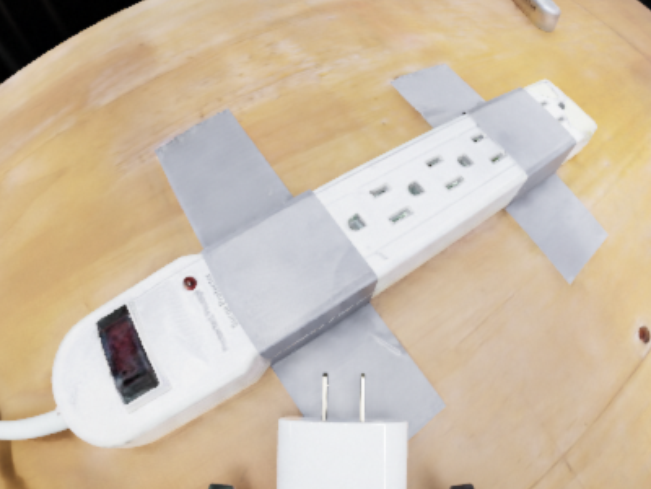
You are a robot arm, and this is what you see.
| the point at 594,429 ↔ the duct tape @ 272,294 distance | 151 mm |
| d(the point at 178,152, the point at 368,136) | 101 mm |
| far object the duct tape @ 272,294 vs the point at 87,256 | the point at 87,256 |
